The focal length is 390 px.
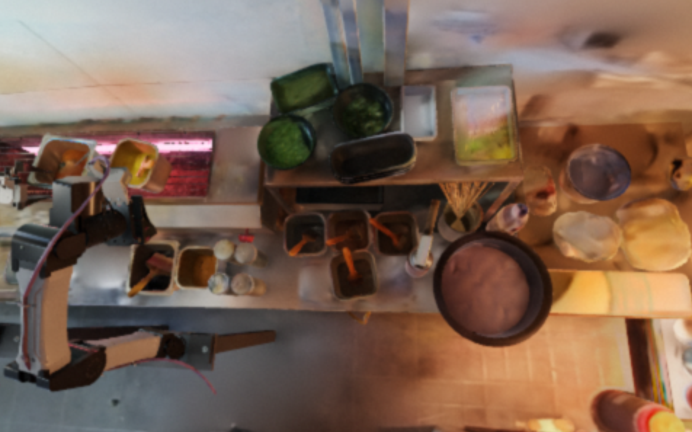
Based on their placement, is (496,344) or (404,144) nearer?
(404,144)

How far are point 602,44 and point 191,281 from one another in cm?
130.0

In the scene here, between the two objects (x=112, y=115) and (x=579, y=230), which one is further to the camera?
(x=112, y=115)

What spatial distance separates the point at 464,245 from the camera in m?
1.09

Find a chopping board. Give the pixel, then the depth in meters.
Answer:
(643, 296), 1.116 meters

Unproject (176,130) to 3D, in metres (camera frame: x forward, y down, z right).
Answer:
(1.191, -0.262, -0.518)

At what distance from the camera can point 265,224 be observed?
1183 millimetres

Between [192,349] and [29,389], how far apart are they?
1682 millimetres

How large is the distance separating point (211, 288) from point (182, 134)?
478mm

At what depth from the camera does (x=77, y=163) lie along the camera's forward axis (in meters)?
1.11

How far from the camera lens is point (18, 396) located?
204.9 centimetres

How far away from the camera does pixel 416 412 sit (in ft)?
6.04

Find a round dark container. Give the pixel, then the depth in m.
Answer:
[476, 294], 1.135 m

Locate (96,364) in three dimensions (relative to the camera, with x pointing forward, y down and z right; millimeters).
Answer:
(727, 277, -466)

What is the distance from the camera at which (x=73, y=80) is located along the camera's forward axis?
1.07 meters

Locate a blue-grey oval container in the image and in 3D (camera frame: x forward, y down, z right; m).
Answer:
(586, 179), at (1.248, -0.114, 0.752)

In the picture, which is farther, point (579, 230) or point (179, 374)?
point (179, 374)

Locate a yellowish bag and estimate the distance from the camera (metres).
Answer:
(641, 233), 1.132 metres

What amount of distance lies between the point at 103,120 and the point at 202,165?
1.115ft

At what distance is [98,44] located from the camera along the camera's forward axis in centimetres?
91.8

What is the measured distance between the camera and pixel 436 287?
3.501ft
